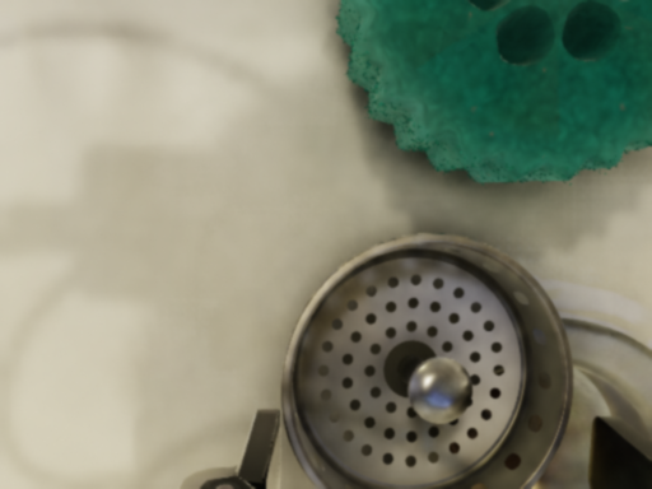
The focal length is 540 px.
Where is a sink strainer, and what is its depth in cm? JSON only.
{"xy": [422, 381], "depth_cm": 13.7}
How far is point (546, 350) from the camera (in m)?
0.16
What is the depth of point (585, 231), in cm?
17.3
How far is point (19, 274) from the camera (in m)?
0.17
